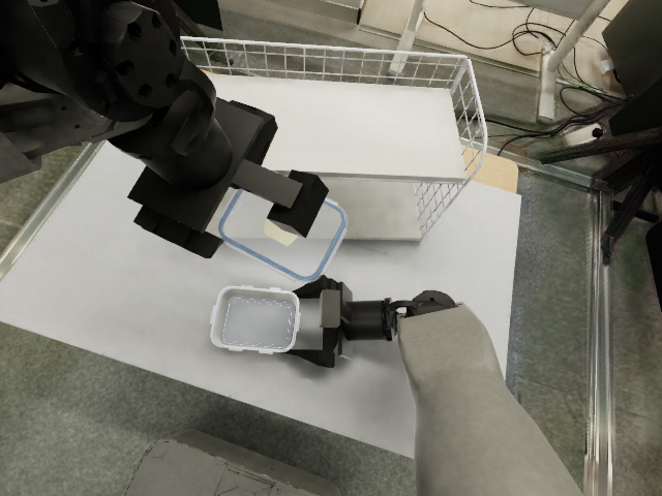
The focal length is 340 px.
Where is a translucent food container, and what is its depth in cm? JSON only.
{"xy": [235, 318], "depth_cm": 53.4}
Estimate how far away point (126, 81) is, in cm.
13.6
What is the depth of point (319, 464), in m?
1.019
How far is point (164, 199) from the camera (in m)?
0.256
